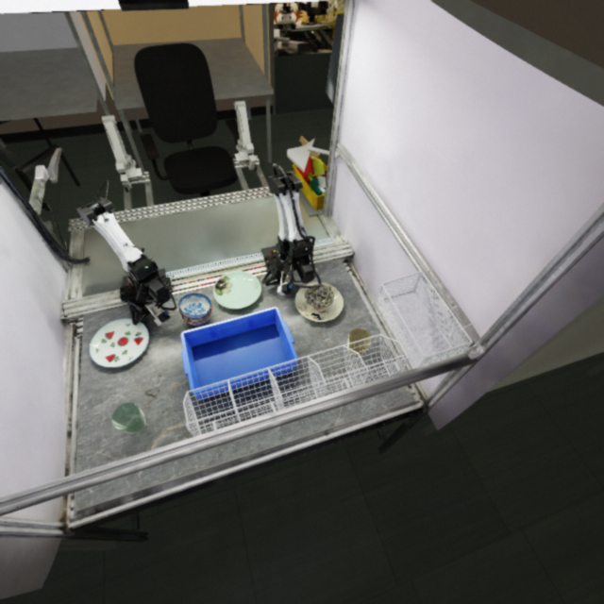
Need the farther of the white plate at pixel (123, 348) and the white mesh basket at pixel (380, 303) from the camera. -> white plate
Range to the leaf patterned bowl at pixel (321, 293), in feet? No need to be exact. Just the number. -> 5
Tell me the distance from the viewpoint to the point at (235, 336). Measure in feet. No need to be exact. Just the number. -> 4
